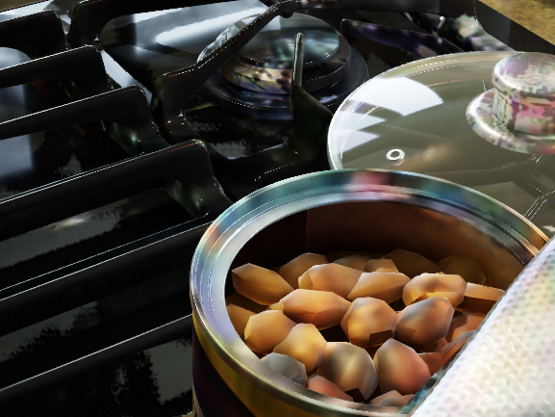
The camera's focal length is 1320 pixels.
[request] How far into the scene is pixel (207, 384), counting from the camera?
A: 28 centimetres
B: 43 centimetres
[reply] A
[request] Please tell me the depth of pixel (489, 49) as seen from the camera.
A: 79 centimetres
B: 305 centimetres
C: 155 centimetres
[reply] A
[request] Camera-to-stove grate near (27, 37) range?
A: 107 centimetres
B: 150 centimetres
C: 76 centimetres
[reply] C
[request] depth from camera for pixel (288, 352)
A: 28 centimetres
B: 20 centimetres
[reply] A
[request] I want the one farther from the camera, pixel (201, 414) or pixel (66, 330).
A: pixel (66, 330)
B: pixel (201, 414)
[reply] A
